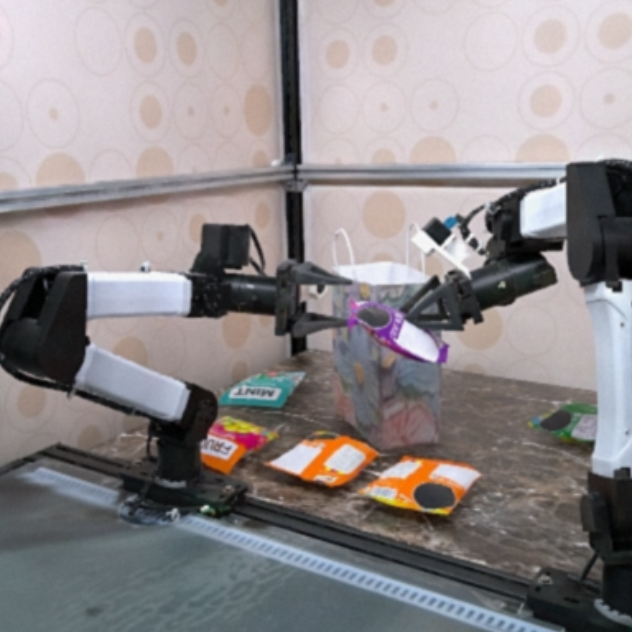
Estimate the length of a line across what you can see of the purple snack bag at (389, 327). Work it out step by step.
Actual size ≈ 14.3 cm
Edge pixels: (352, 309), (447, 356)
Apparent size = √((447 - 352)² + (356 - 309)²) = 106 px
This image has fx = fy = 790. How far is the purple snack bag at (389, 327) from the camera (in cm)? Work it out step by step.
Depth = focal length · actual size / apparent size = 790 · 14.3 / 106 = 106.6 cm
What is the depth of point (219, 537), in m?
1.017
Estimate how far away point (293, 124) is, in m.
1.750
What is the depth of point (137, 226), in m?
1.435
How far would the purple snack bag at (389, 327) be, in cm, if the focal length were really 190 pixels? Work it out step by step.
Depth = focal length · actual size / apparent size = 190 · 14.3 / 106 = 25.6 cm
